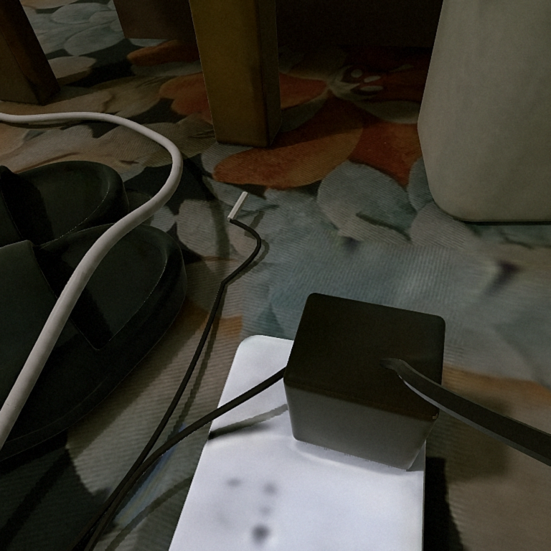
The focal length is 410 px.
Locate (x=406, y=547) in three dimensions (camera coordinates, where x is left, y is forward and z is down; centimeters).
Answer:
(-4.4, 13.9, 9.2)

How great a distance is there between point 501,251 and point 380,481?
17.3 cm

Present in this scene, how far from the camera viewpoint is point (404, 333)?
0.13 meters

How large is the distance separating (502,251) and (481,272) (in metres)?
0.03

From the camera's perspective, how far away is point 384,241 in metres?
0.27

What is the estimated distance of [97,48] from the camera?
20.63 inches

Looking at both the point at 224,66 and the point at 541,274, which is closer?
the point at 541,274

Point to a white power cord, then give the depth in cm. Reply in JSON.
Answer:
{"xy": [18, 393], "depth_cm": 17.2}

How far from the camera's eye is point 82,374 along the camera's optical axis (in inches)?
7.47

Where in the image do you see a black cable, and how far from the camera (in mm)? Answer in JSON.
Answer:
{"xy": [276, 377], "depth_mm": 160}

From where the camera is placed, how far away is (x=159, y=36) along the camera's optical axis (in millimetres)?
526

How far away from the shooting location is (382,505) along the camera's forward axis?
5.80 inches

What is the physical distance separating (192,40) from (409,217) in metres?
0.40

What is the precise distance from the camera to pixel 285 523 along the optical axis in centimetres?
14.6

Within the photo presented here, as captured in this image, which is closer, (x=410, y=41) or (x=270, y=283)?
(x=270, y=283)

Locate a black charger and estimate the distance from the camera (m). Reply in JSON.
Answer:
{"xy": [318, 374], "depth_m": 0.123}

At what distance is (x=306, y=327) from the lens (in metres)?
0.13

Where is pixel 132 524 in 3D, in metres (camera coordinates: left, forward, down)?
(0.061, 0.175, 0.107)

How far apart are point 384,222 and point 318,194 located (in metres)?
0.06

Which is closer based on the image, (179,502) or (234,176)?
(179,502)
